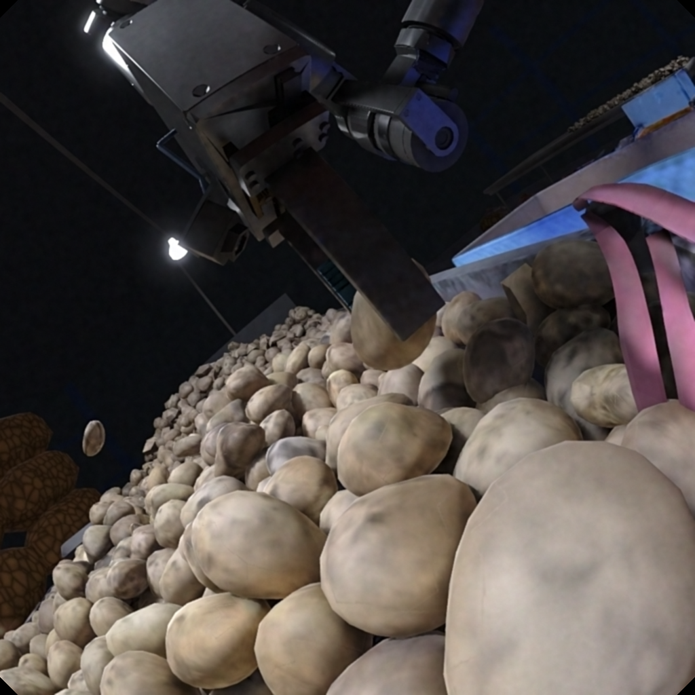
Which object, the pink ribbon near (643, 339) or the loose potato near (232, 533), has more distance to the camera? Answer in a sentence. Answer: The loose potato is deeper.
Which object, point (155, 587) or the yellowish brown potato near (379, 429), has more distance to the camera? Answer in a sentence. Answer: Point (155, 587) is deeper.
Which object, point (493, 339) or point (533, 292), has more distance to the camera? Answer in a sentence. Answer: Point (533, 292) is deeper.
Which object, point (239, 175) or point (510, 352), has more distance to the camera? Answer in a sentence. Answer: Point (510, 352) is deeper.
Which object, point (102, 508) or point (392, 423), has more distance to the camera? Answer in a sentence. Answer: Point (102, 508) is deeper.
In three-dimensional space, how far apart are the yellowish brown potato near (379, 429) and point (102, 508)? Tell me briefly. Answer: Straight line: 47.4 cm.
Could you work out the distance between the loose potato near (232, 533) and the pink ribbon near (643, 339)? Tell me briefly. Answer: Looks like 14.8 cm.
